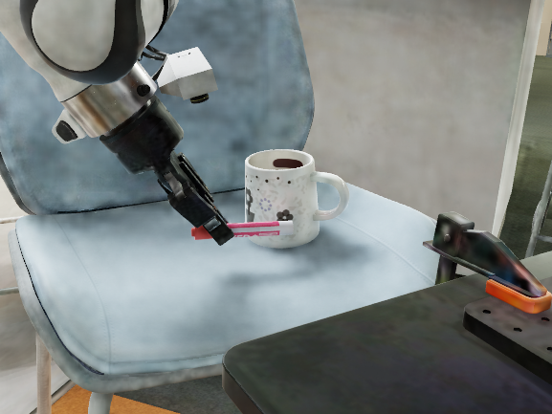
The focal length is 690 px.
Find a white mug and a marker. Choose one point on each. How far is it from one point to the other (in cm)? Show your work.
White mug: pixel (272, 189), depth ≈ 84.2 cm
Marker: pixel (260, 227), depth ≈ 80.7 cm
Difference in the image plane ≈ 4.7 cm
Depth difference = 84.2 − 80.7 = 3.5 cm
Distance = √(difference in the image plane² + depth difference²) = √(4.7² + 3.5²) = 5.9 cm
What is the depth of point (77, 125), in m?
0.705
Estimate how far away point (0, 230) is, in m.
2.317
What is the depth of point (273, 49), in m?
1.061
